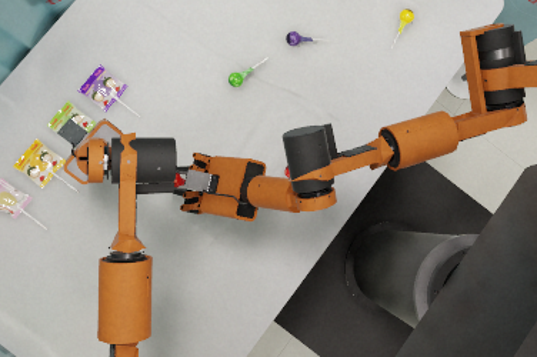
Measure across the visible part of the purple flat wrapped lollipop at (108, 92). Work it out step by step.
Real size: about 10.7 cm
Opposite edges: (88, 77), (139, 116)
Size in pixels = sqrt((139 - 88)^2 + (116 - 77)^2) = 64 px
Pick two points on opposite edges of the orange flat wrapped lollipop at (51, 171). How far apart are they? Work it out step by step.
Real size: about 5.7 cm
Opposite edges: (40, 187), (62, 158)
Size in pixels = sqrt((62 - 40)^2 + (187 - 158)^2) = 36 px
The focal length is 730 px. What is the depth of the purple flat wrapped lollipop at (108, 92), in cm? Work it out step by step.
Depth = focal length * real size / size in pixels = 730 * 10.7 / 64 = 122.0 cm
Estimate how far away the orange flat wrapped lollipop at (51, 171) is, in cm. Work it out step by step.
Depth = focal length * real size / size in pixels = 730 * 5.7 / 36 = 115.6 cm
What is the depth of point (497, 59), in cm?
99.1
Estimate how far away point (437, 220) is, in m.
1.603
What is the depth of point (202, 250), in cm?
120.6
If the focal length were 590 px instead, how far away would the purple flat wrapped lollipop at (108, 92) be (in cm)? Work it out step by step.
Depth = focal length * real size / size in pixels = 590 * 10.7 / 64 = 98.6 cm
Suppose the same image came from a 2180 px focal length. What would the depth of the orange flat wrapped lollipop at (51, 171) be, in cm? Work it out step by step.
Depth = focal length * real size / size in pixels = 2180 * 5.7 / 36 = 345.2 cm
